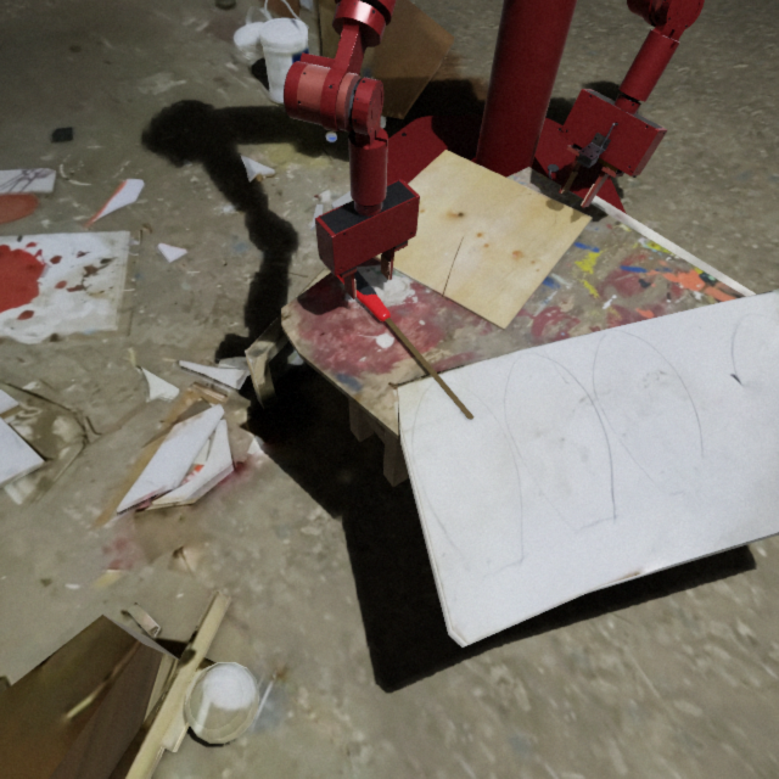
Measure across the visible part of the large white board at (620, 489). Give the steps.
Actual span ~ 34.6 cm
Endpoints: (581, 334), (642, 576)
Span in the image = sqrt((642 - 581)**2 + (576 - 334)**2) = 250 px
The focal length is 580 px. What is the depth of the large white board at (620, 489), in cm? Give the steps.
Depth = focal length * actual span / span in the image = 580 * 34.6 / 250 = 80.3 cm
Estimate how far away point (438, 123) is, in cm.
152.4
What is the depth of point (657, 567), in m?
0.72
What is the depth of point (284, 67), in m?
1.86
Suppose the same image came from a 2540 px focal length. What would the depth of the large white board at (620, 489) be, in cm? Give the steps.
Depth = focal length * actual span / span in the image = 2540 * 34.6 / 250 = 351.5 cm
